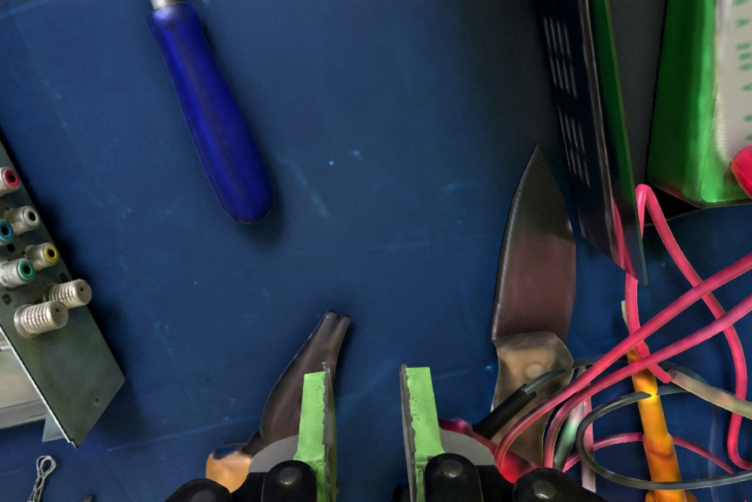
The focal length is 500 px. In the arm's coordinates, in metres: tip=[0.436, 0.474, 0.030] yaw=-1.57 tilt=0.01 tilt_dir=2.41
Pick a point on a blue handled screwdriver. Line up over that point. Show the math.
Blue handled screwdriver: at (175, 28)
Spot straight below the gripper: (367, 320)
Error right in the picture ≈ -0.051 m
Error up in the picture ≈ 0.109 m
Picture right, in the arm's axes = (cos(yaw), sin(yaw)) = (cos(-1.57), sin(-1.57)) = (0.001, -1.000)
Picture up, in the arm's axes = (-sin(yaw), cos(yaw)) = (1.000, 0.001)
Move = error right * picture right + error up * picture up = -0.051 * (0.001, -1.000) + 0.109 * (1.000, 0.001) = (0.109, 0.051) m
Goal = tip + move = (0.436, 0.474) + (0.109, 0.051) = (0.545, 0.525) m
Distance to move = sqrt(0.109^2 + 0.051^2) = 0.120 m
Already lined up (within 0.02 m)? 0.120 >= 0.02, so no
